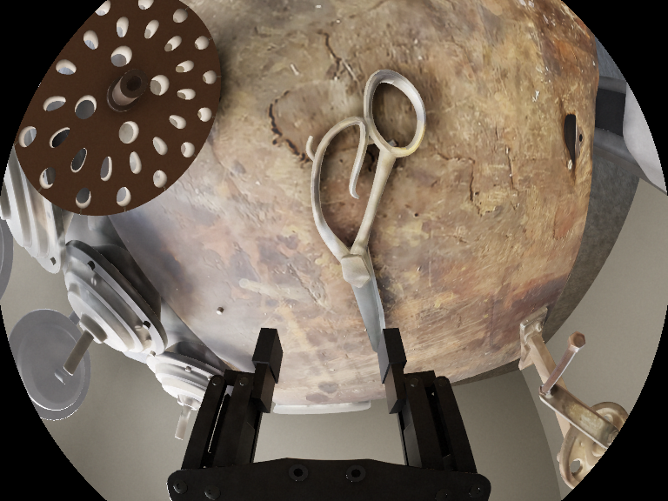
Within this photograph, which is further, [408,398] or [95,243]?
[95,243]

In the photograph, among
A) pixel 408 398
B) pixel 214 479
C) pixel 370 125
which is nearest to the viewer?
pixel 214 479

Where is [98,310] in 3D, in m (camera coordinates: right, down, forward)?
(-0.267, 0.069, 0.161)

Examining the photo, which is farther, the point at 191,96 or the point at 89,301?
the point at 89,301

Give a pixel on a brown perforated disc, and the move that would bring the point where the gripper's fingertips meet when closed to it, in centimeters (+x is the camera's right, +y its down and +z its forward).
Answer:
(150, 117), offset (-9.8, -11.2, -1.0)

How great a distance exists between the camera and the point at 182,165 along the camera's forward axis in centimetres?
11.6

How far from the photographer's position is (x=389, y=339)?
85 millimetres

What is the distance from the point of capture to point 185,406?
0.901ft

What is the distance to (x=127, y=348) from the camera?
0.20 meters

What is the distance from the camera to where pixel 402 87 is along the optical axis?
0.11 metres

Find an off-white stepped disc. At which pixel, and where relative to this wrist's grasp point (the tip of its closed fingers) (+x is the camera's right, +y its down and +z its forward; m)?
(102, 298), offset (-0.255, 0.013, 0.069)

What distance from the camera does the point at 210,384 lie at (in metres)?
0.06

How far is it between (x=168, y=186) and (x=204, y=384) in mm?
313

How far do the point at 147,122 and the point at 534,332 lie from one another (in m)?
0.52

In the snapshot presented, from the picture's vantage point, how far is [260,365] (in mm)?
75

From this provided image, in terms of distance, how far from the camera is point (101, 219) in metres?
0.20

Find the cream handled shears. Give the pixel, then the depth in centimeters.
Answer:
(372, 313), 21.7 centimeters

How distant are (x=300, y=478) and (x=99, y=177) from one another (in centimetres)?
15.0

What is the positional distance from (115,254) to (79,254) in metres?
0.05

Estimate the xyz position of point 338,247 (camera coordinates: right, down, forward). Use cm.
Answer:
(0.4, -0.2, 17.8)
